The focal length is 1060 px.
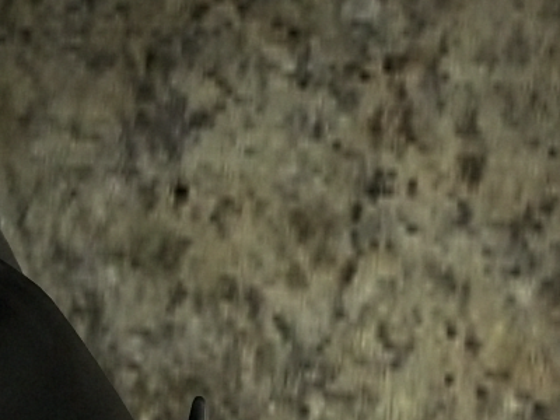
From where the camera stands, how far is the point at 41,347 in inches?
5.04

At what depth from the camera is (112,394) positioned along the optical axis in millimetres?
138

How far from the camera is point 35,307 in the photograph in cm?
13.5

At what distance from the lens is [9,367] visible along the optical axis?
0.394 feet

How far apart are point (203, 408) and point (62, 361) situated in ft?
0.28

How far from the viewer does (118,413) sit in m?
0.14

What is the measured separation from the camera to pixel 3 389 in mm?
117

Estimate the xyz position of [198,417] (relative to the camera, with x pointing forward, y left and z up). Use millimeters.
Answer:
(210, 16, -41)

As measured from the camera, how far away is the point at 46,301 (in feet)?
0.46

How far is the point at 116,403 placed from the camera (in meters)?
0.14

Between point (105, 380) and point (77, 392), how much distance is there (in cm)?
1.2

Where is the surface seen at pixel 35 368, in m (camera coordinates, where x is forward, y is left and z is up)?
(0.124, 0.029, -0.019)

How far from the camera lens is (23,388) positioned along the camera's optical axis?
120 mm

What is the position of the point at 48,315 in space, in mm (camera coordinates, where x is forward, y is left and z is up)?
(137, 30, -14)
